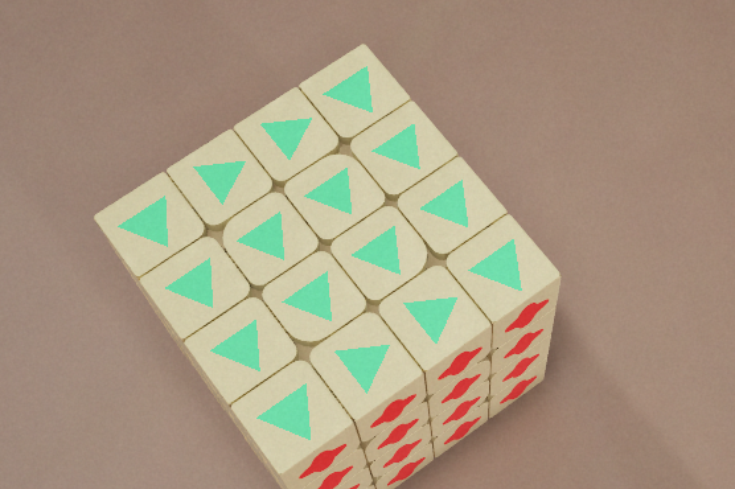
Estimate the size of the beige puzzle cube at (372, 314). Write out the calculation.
True size ≈ 7.8 cm
Opposite edges: (235, 124), (462, 438)
Apparent size = √((462 - 235)² + (438 - 124)²) = 387 px
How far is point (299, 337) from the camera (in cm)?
21.0
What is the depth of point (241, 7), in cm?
30.2
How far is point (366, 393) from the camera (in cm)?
20.7
